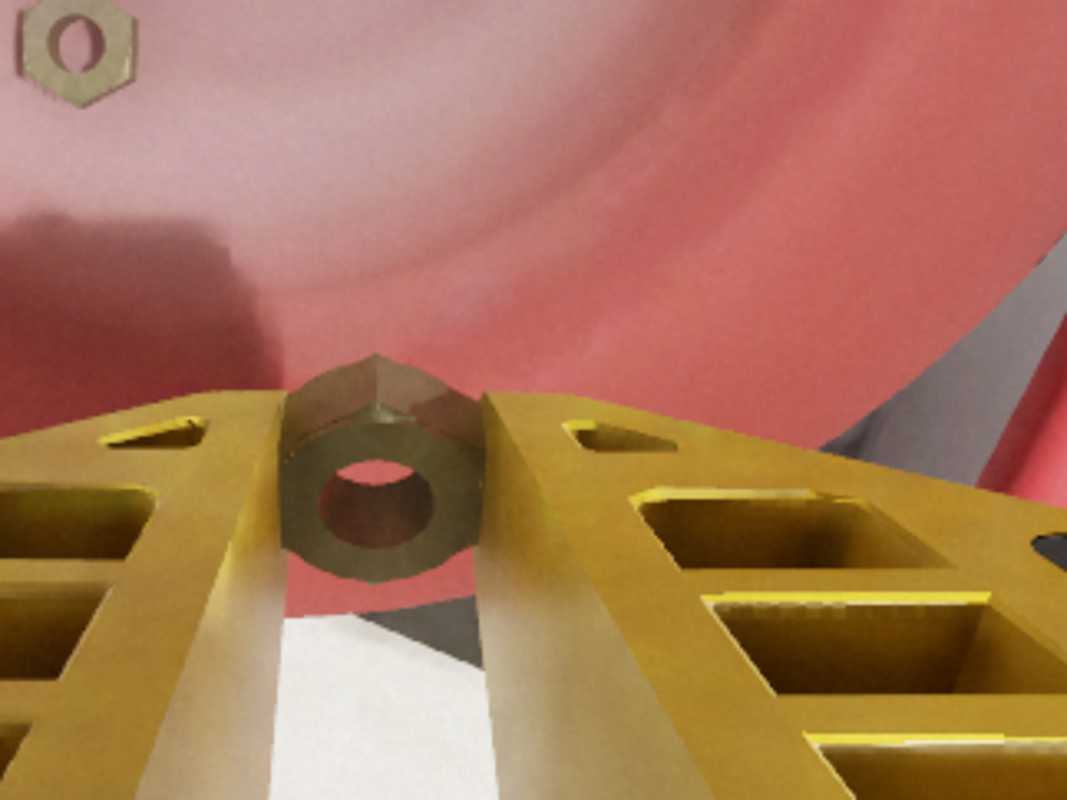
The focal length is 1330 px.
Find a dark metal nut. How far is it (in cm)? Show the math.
Pixel: (368, 424)
Edge pixels: (278, 469), (484, 469)
Size in pixels = 484 - 278 = 206 px
True size ≈ 1.3 cm
Distance = focal length × true size / size in pixels = 1330 × 1.3 / 206 = 8.4 cm
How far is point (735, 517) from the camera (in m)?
0.065
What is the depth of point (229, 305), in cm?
16.1
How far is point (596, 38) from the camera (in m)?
0.158
